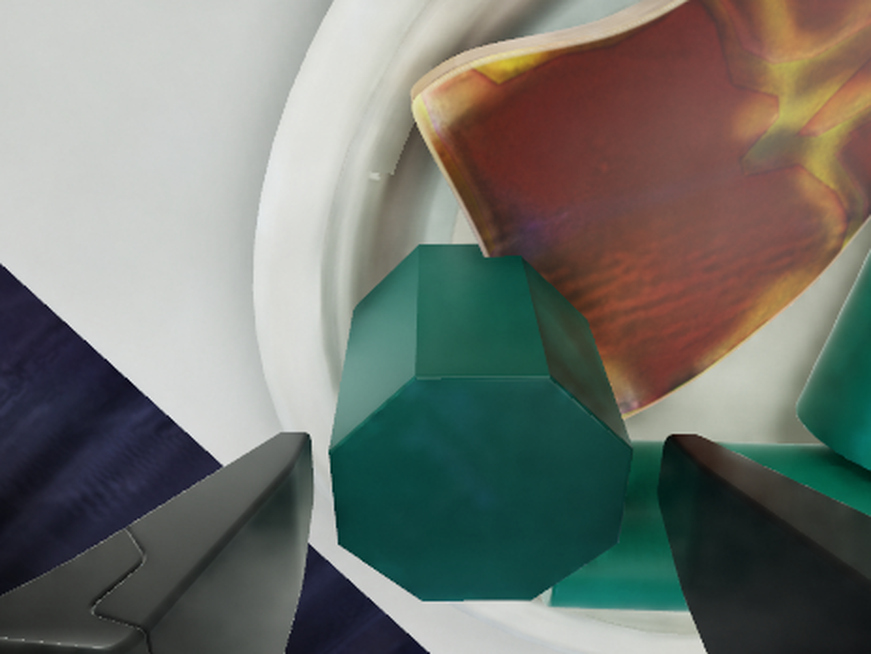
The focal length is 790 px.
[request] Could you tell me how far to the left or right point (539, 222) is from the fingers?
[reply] right: 0.8 cm
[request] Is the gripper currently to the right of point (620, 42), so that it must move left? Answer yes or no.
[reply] no
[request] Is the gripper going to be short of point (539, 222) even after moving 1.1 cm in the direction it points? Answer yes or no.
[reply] yes
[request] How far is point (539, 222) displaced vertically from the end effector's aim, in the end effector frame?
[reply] up: 3.0 cm
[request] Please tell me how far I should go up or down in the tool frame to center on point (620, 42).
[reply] up: 5.5 cm
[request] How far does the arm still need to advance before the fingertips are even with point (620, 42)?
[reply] 1.9 cm
